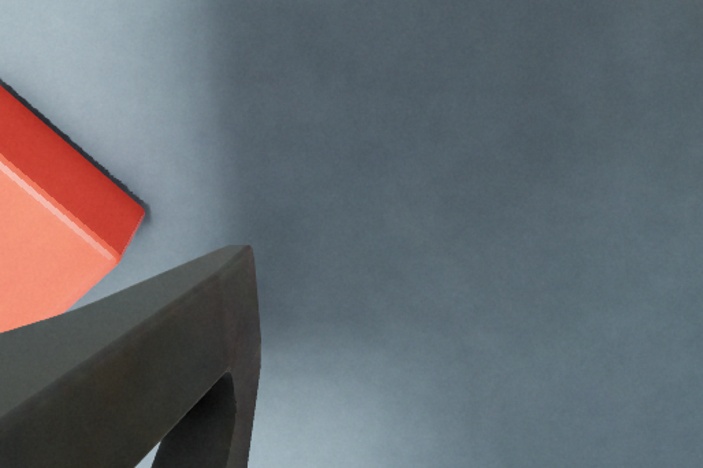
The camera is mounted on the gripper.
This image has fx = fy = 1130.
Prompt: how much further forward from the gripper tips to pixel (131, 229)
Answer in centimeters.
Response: 4.2

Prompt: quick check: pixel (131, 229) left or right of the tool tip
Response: left

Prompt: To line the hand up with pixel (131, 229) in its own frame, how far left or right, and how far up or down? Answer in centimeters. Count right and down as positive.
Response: [-5.2, 1.5]

